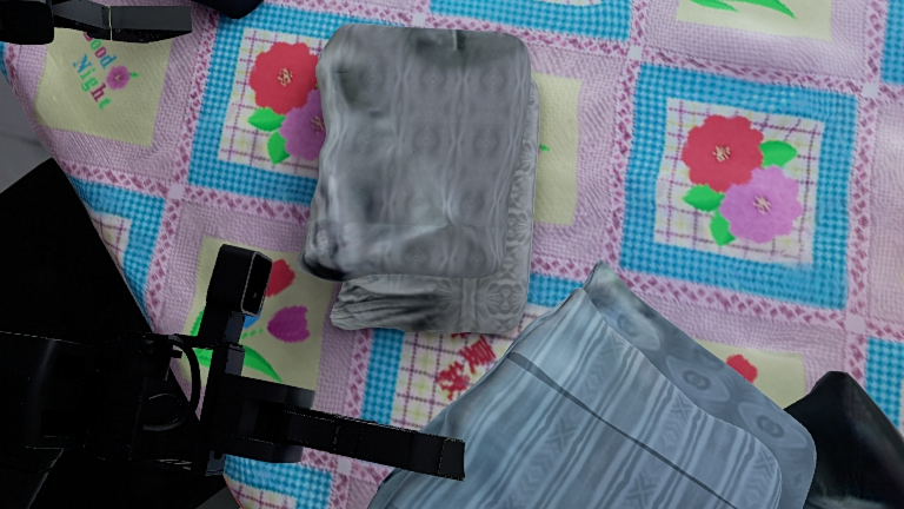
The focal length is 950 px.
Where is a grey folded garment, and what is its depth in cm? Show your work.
Position in the image: (393, 186)
Opposite edges: (409, 332), (429, 28)
Span in the image = √((429 − 409)² + (332 − 28)²) = 305 px
Actual span ≈ 31.5 cm
Distance from the camera = focal length × actual span / span in the image = 950 × 31.5 / 305 = 98.1 cm
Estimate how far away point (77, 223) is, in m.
1.412
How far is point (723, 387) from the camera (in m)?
0.711
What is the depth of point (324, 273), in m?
0.919
